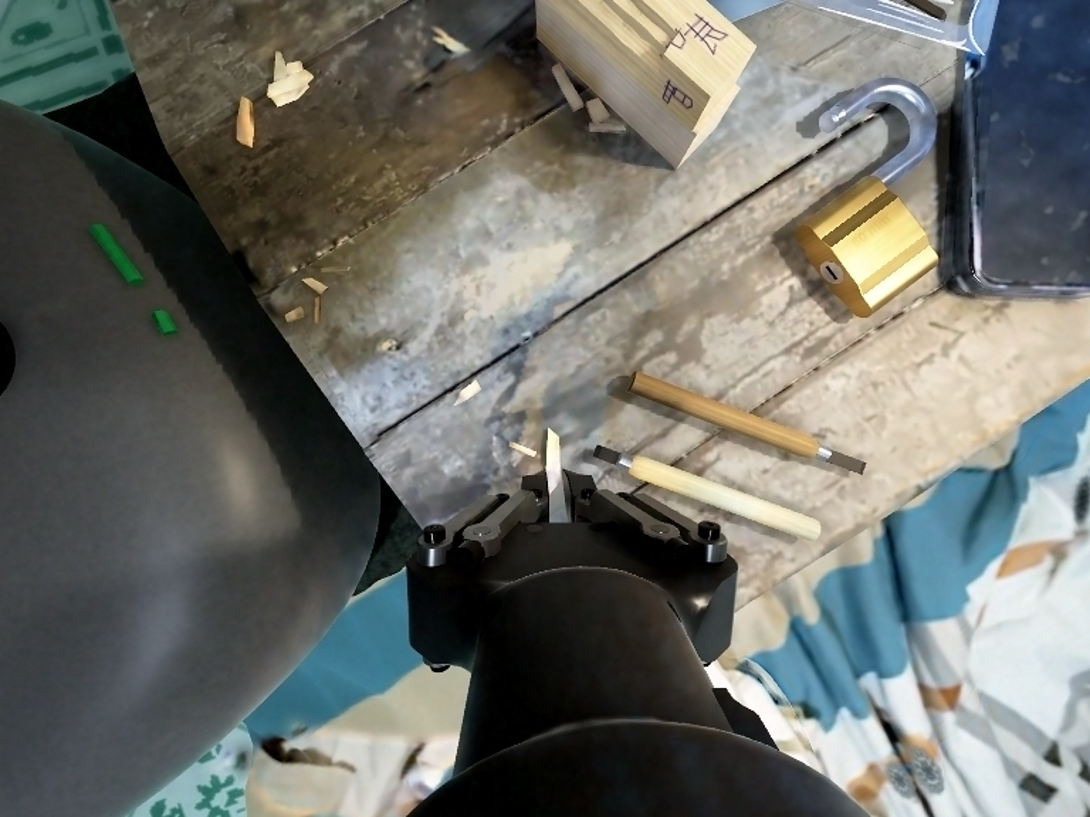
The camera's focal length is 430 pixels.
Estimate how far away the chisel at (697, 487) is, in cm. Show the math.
Real size ≈ 12.6 cm
Edge pixels: (594, 450), (820, 532)
Size in pixels = sqrt((820 - 594)^2 + (532 - 450)^2) = 240 px
Depth = focal length * real size / size in pixels = 430 * 12.6 / 240 = 22.6 cm
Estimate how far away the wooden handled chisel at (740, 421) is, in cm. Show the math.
Real size ≈ 13.8 cm
Edge pixels: (628, 380), (864, 468)
Size in pixels = sqrt((864 - 628)^2 + (468 - 380)^2) = 252 px
Depth = focal length * real size / size in pixels = 430 * 13.8 / 252 = 23.5 cm
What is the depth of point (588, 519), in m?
0.165
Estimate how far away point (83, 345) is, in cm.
24.7
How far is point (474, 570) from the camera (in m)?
0.115
